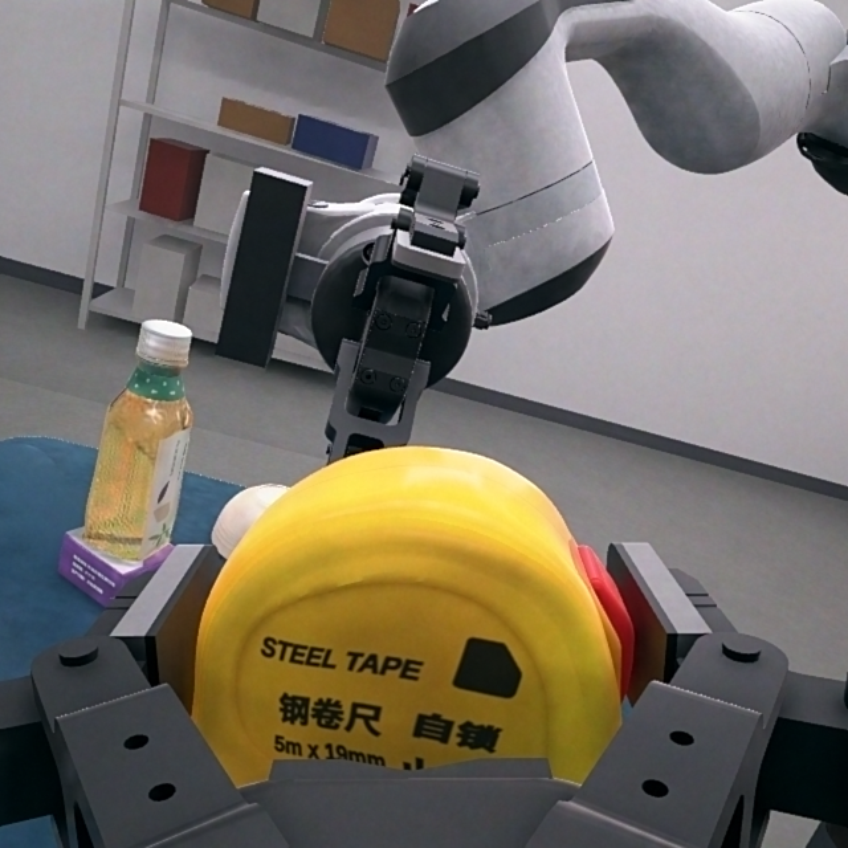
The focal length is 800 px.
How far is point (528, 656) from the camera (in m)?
0.121
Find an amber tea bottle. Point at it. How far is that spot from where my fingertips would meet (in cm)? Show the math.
Where the fingertips would meet: at (413, 585), depth: about 15.6 cm
Amber tea bottle: at (137, 432), depth: about 63.9 cm
Forward = object depth - fingertip depth = 63.9 - 15.6 = 48.3 cm
Right of the fingertips: about -22.7 cm
Down from the fingertips: about -2.5 cm
Total distance = sqrt(forward^2 + right^2 + down^2) = sqrt(48.3^2 + (-22.7)^2 + (-2.5)^2) = 53.4 cm
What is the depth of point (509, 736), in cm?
12.4
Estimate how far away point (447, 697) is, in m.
0.121
